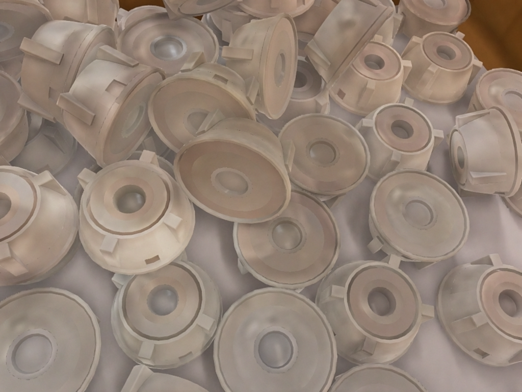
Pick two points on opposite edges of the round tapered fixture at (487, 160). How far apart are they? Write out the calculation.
Real size ≈ 3.5 cm
Edge pixels: (477, 111), (494, 194)
Apparent size = sqrt((494 - 477)^2 + (194 - 111)^2) = 85 px
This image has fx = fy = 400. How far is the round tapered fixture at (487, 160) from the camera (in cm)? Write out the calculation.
Distance = focal length * real size / apparent size = 400 * 3.5 / 85 = 16.5 cm
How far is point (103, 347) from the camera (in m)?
0.134
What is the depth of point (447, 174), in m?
0.182
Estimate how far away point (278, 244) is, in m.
0.141
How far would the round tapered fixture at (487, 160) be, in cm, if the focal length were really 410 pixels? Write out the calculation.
Distance = focal length * real size / apparent size = 410 * 3.5 / 85 = 16.9 cm
